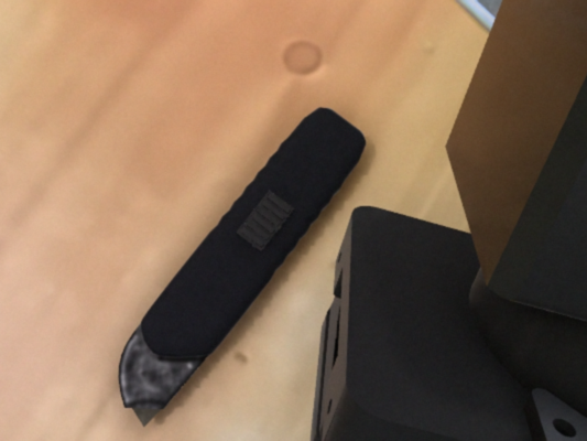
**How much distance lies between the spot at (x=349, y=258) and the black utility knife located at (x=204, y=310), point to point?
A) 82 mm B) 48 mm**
A

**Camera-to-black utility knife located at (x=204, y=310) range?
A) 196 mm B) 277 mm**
A

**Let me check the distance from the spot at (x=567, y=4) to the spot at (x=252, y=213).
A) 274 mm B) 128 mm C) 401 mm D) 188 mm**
B

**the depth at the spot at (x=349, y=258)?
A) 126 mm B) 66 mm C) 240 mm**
A

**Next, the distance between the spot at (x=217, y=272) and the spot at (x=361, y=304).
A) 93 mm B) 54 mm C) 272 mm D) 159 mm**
A

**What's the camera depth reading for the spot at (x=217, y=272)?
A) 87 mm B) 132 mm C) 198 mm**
C

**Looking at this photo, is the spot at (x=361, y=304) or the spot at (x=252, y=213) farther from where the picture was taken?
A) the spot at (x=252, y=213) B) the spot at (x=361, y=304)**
A

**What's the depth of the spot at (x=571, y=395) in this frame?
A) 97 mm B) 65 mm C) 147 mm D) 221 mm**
A

